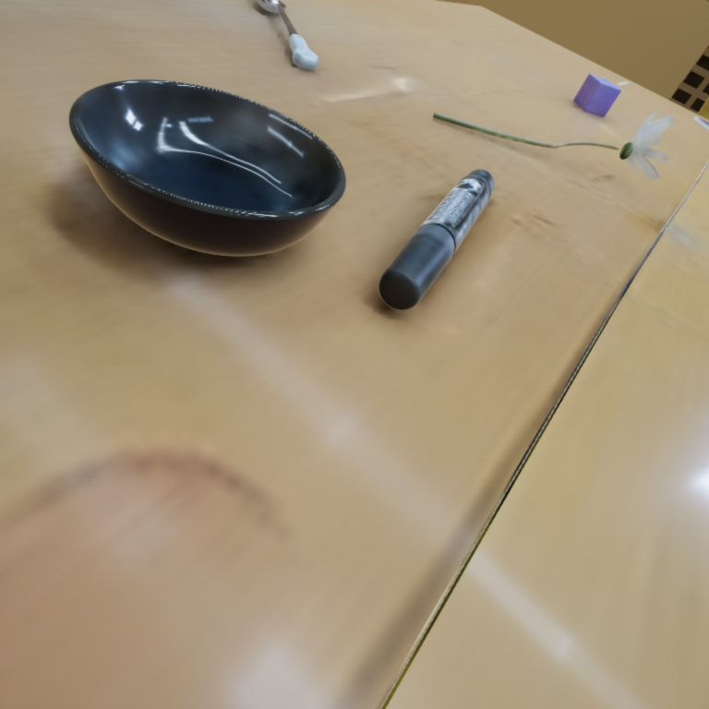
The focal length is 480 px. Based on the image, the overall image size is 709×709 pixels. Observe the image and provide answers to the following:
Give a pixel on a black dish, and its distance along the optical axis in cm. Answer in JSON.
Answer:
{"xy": [202, 148], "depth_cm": 20.0}

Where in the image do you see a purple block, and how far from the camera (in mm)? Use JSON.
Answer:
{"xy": [594, 94], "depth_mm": 513}

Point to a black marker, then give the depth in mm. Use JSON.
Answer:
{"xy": [460, 211], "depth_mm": 216}

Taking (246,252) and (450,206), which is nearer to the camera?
(246,252)

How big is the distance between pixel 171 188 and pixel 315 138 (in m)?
0.062

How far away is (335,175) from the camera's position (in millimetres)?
185

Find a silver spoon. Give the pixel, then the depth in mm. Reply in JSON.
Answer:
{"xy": [310, 58], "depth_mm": 337}

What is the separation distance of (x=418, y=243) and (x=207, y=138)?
99mm

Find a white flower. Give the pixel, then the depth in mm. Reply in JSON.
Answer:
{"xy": [649, 138], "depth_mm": 357}

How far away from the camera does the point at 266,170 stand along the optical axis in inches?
8.04

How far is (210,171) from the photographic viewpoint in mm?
193

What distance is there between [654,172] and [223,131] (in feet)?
1.067

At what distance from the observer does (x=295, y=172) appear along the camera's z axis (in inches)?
7.95

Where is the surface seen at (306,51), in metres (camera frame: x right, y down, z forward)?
(-0.034, -0.214, 0.341)

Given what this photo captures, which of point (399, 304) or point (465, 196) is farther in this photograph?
point (465, 196)

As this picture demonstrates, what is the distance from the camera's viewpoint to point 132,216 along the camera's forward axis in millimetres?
153

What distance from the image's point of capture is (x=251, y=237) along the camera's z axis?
15.3 centimetres

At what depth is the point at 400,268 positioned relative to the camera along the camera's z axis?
6.84 inches

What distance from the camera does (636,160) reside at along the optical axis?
1.217 feet

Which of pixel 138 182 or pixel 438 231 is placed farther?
pixel 438 231

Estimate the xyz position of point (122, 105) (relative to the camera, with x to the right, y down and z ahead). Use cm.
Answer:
(-8.5, -9.1, 17.7)

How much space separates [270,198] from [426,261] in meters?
0.068
